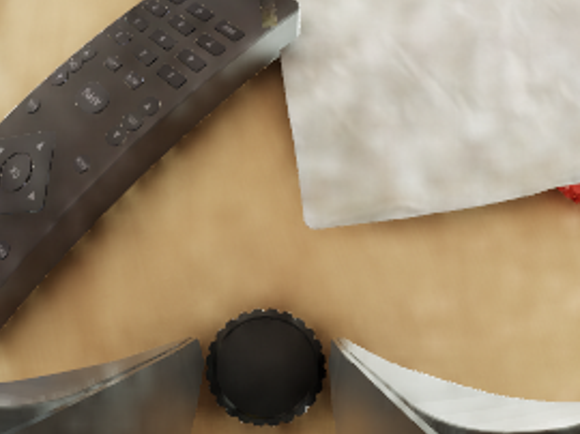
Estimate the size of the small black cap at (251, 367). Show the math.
True size: about 3.1 cm
Opposite edges: (208, 367), (324, 367)
Size in the image = 324 - 208 = 116 px
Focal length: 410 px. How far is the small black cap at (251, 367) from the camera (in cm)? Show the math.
Depth = focal length * true size / size in the image = 410 * 3.1 / 116 = 11.0 cm
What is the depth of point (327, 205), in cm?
12.5
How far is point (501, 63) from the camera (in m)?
0.13
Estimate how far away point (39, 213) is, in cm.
10.5
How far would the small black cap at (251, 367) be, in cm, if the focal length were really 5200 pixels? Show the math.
Depth = focal length * true size / size in the image = 5200 * 3.1 / 116 = 139.0 cm
